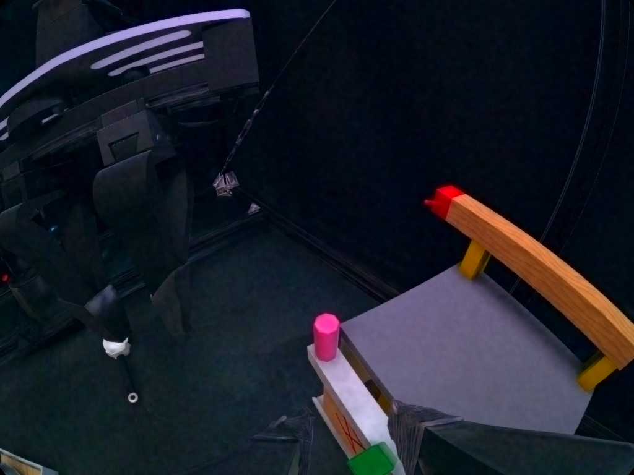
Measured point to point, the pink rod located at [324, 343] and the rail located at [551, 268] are 0.139 metres apart.
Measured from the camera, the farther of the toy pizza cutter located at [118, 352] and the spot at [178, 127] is the toy pizza cutter located at [118, 352].
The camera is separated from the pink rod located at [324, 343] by 0.127 metres.
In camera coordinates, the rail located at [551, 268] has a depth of 0.116 metres.
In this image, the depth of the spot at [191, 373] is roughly 0.260 metres.
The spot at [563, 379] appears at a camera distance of 0.103 metres.
